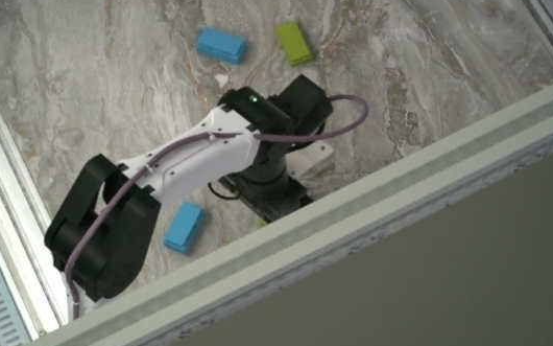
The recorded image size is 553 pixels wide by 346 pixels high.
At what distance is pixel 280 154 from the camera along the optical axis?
1.763 m

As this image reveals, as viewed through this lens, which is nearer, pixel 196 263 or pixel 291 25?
pixel 196 263

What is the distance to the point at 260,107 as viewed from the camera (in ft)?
5.681

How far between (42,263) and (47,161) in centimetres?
14.9

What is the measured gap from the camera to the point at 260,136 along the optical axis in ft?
5.579

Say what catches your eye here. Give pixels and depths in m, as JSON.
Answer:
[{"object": "long lime green toy brick", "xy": [286, 35], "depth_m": 2.131}, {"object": "blue toy brick", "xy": [175, 239], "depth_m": 2.008}]

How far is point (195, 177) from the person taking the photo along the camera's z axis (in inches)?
65.03

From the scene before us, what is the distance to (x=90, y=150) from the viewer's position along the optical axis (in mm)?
2101

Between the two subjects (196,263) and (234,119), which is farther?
(234,119)

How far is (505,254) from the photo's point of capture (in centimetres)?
107.9

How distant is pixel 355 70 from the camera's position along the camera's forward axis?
2.117 metres

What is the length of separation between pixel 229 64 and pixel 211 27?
0.065 meters

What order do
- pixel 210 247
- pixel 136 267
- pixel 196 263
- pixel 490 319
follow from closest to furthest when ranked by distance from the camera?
pixel 196 263 → pixel 490 319 → pixel 136 267 → pixel 210 247

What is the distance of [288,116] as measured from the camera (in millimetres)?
1790

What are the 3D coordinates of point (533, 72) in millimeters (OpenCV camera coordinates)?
(349, -136, 2093)

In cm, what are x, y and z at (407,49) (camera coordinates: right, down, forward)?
(18.0, -17.0, 212.3)

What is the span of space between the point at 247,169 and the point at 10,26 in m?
0.554

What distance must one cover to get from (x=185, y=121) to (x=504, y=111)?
1.171 metres
